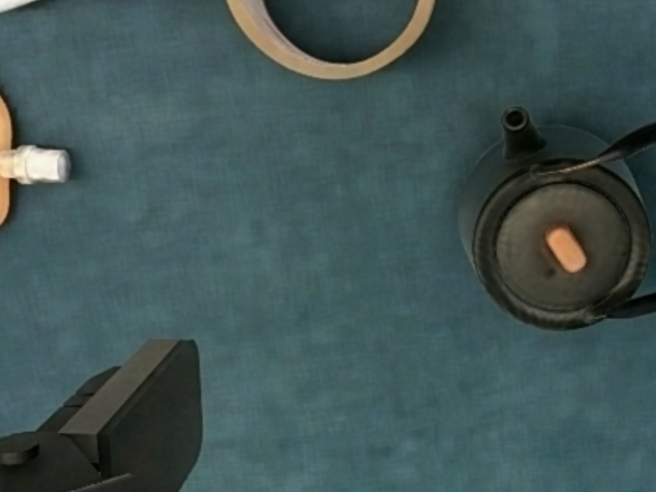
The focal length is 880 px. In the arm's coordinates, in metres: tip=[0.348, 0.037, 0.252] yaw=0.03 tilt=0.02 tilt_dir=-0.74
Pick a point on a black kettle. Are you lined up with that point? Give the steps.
Black kettle: at (525, 163)
Where the gripper would land: (455, 136)
Error right in the picture ~ 0.031 m
Error up in the picture ~ -0.002 m
Picture right, in the arm's axes = (cos(yaw), sin(yaw)) = (cos(0.03), sin(0.03)) = (1.000, 0.030)
Picture up, in the arm's axes = (-sin(yaw), cos(yaw)) = (-0.030, 1.000)
Move = error right * picture right + error up * picture up = 0.031 * (1.000, 0.030) + (-0.002) * (-0.030, 1.000) = (0.031, -0.001) m
New position = tip + move = (0.348, 0.037) + (0.031, -0.001) = (0.379, 0.036) m
Length of the move = sqrt(0.031**2 + (-0.001)**2) = 0.031 m
Lined up (within 0.02 m)? 0.031 >= 0.02, so no
